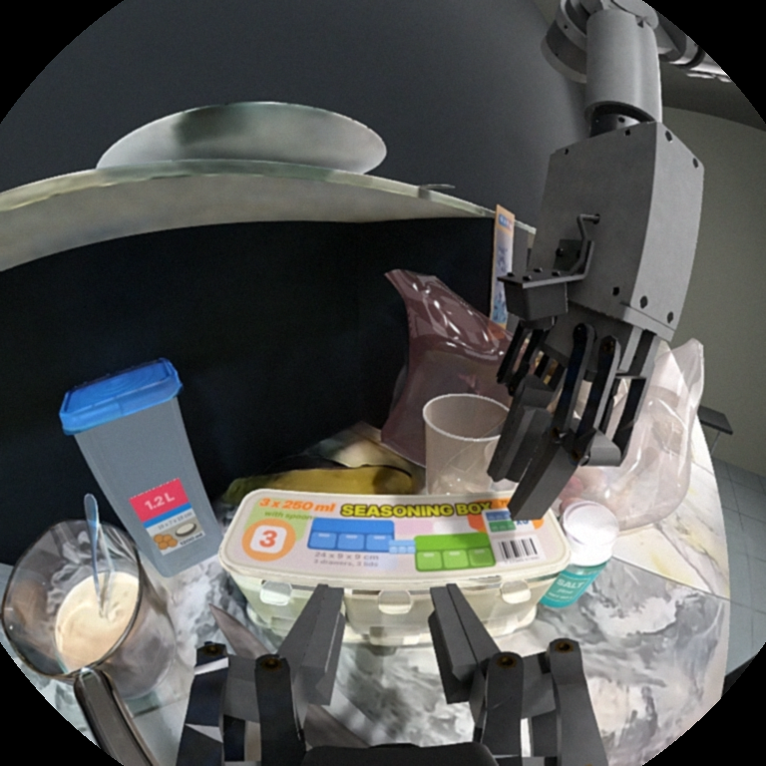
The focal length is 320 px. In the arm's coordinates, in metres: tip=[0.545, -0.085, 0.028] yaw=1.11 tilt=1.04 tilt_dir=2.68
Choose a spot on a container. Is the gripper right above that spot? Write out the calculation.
Container: at (125, 461)
Going straight down, the gripper lands at: (385, 670)
Offset right in the image ≈ -0.199 m
Offset up in the image ≈ 0.073 m
Image right, in the arm's axes = (cos(yaw), sin(yaw)) = (cos(1.11), sin(1.11)) = (0.445, 0.896)
Image up, in the arm's axes = (-sin(yaw), cos(yaw)) = (-0.896, 0.445)
Move = offset right × image right + offset up × image up = -0.199 × (0.445, 0.896) + 0.073 × (-0.896, 0.445) = (-0.154, -0.146) m
Goal = tip + move = (0.545, -0.085) + (-0.154, -0.146) = (0.391, -0.231) m
Length of the move = √((-0.154)² + (-0.146)²) = 0.212 m
Lined up (within 0.02 m)? 0.212 ≥ 0.02, so no
